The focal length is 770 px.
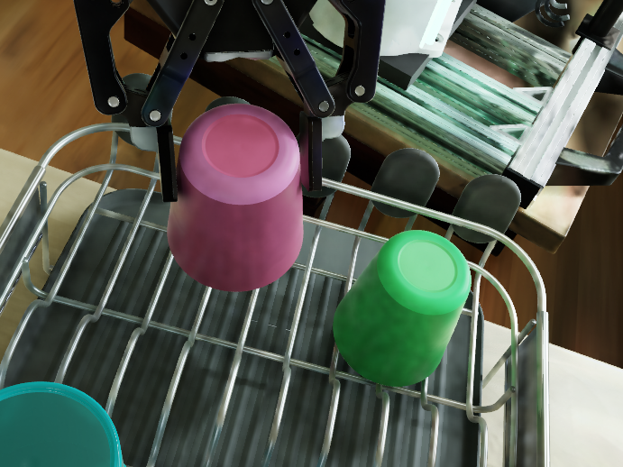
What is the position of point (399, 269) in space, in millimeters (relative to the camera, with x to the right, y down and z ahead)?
(51, 20, 441)

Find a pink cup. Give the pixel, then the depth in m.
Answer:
[232,170], 0.357 m

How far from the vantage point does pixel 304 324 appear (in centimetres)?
54.1

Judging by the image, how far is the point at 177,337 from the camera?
1.680ft

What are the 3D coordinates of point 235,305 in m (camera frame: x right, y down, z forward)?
(-0.053, 0.050, 0.539)

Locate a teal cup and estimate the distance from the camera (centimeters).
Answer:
(17, 462), 28.9 centimeters

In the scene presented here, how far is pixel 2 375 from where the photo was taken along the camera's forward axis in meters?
0.420

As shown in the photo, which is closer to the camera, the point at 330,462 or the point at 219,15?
the point at 219,15

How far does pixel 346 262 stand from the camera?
58.2 cm

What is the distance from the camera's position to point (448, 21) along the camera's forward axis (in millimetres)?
846

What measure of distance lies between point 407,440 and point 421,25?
45.0cm

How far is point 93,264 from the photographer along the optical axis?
20.94 inches

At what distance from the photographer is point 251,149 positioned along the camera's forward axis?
364mm

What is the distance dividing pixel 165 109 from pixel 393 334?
195 millimetres

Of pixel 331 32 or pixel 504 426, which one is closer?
pixel 504 426

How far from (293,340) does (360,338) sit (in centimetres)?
4.8

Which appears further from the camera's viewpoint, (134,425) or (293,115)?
(293,115)

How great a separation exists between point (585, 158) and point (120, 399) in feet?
1.783

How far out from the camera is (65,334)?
0.495 meters

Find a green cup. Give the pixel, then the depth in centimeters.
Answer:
(376, 313), 45.3 centimeters
